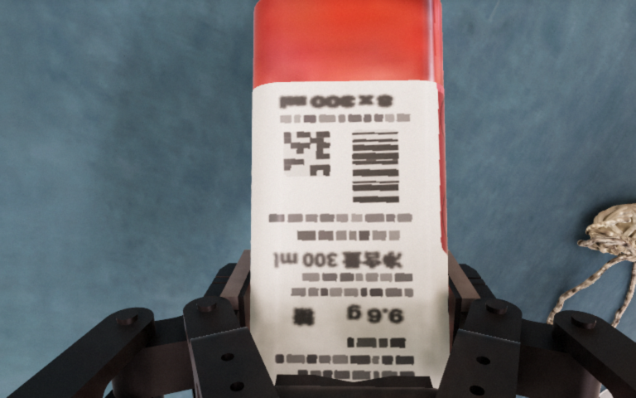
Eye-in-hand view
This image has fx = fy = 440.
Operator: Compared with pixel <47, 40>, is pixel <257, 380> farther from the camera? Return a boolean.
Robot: False
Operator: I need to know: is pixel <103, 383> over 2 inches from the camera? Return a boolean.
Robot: True
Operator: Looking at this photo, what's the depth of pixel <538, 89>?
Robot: Approximately 11.4 inches
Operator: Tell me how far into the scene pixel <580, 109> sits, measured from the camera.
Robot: Approximately 12.3 inches
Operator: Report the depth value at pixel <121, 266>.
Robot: Approximately 9.4 inches
